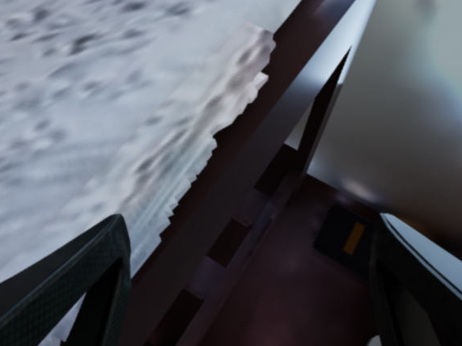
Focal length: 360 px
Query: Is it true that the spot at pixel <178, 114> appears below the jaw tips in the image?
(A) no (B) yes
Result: (A) no
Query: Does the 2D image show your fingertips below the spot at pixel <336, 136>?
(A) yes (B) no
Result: (A) yes
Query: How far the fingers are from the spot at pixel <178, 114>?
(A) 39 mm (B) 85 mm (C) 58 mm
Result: (B) 85 mm
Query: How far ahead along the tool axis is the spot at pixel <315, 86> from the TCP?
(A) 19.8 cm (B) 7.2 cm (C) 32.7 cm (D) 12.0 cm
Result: (A) 19.8 cm
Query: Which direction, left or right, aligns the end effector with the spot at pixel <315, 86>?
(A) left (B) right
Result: (B) right
